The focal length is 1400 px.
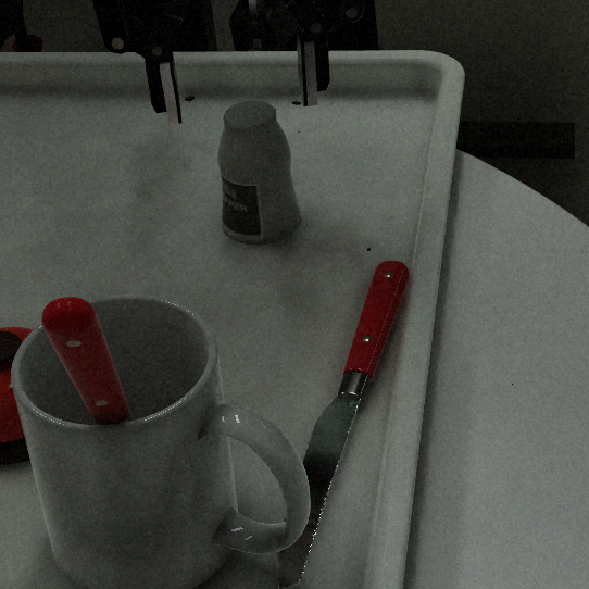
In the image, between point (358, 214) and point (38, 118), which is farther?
point (38, 118)

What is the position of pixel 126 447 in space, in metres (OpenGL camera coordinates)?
(-0.062, -0.056, -0.517)

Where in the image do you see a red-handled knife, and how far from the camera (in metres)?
[380, 324], 0.682 metres

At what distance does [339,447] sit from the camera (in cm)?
62.6

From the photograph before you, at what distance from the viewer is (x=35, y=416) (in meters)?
0.521

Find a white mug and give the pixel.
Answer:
[174, 488]

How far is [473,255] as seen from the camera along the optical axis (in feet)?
2.444

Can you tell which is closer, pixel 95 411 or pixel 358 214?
pixel 95 411

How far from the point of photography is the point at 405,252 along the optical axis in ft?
2.430

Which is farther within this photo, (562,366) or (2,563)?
(562,366)

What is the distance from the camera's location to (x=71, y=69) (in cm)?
89.3

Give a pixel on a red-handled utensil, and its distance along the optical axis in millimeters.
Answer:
[73,322], 445 millimeters

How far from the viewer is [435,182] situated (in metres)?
0.747

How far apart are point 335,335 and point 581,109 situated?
1.610 m

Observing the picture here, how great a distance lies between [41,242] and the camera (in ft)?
2.542

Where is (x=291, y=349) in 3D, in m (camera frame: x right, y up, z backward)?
(-0.001, -0.027, -0.688)

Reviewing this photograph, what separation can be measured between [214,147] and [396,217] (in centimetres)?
13.4

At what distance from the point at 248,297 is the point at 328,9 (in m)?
0.153

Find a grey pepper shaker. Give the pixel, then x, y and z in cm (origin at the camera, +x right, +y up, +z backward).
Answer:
(259, 205), at (-1.9, 4.7, -74.5)

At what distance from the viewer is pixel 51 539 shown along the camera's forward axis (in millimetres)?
578

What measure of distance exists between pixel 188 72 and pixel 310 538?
386mm
